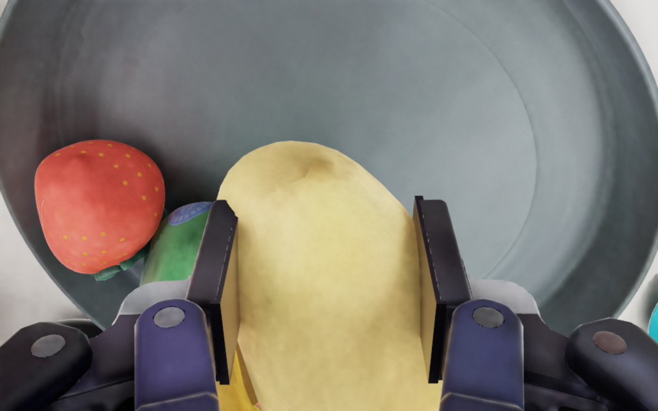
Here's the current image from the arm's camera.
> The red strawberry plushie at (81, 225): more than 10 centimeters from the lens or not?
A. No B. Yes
B
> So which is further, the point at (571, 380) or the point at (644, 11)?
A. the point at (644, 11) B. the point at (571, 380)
A
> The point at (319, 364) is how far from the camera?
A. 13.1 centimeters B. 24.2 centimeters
A
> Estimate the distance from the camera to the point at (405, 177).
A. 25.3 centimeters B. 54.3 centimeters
A
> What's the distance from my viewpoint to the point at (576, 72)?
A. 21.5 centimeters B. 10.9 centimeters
A
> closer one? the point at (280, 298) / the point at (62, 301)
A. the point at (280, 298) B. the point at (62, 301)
A
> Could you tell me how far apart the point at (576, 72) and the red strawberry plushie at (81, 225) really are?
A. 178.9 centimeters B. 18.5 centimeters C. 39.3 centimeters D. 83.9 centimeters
B
